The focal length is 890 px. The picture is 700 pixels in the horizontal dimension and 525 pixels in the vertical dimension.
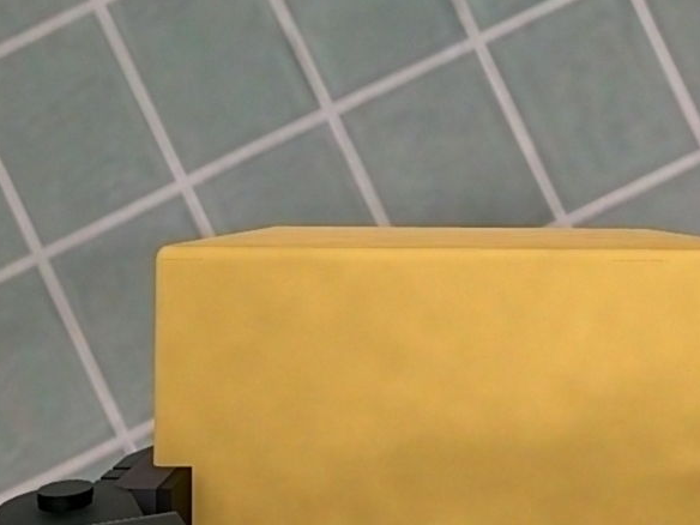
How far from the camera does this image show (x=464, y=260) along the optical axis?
0.325ft

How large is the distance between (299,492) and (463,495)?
18 millimetres

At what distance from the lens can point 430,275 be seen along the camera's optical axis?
10.0 centimetres

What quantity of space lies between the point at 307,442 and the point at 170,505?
0.016m

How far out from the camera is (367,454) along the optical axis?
0.102m

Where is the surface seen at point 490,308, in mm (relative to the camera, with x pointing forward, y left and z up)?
(99, -16, -5)

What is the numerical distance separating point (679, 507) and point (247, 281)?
0.054 meters

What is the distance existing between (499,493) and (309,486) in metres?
0.021

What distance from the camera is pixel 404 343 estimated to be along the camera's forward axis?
10.0cm

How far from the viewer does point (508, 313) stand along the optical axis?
0.325ft

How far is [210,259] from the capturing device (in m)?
0.102

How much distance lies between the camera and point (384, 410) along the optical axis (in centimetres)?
10.1

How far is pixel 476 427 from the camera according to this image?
0.100 meters

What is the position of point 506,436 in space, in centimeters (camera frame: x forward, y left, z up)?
(10.0, -1.7, -1.9)

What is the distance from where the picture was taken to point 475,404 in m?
0.100

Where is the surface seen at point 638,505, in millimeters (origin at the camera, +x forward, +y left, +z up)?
(99, -32, -27)

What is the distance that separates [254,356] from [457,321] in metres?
0.023
